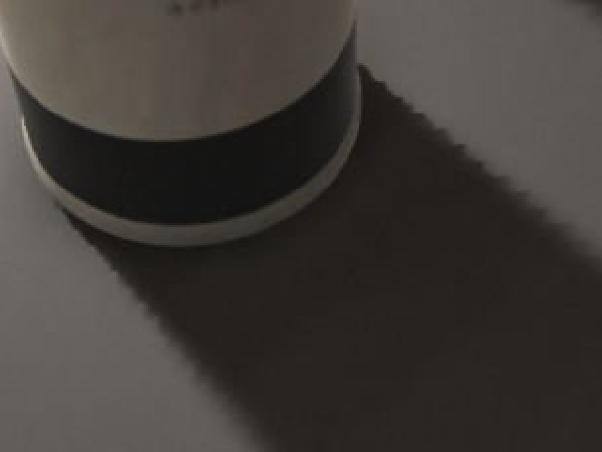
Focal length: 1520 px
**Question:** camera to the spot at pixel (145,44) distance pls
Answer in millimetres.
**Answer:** Approximately 190mm.

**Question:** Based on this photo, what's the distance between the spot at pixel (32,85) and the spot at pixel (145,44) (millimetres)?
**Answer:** About 26mm apart.

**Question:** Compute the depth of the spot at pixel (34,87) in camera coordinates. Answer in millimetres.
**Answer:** About 208mm from the camera.

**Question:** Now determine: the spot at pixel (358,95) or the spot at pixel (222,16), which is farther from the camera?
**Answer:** It would be the spot at pixel (358,95).

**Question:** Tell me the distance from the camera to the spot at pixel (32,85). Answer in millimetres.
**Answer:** Somewhere near 208mm.

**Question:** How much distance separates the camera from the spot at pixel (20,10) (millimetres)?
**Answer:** Approximately 194mm.

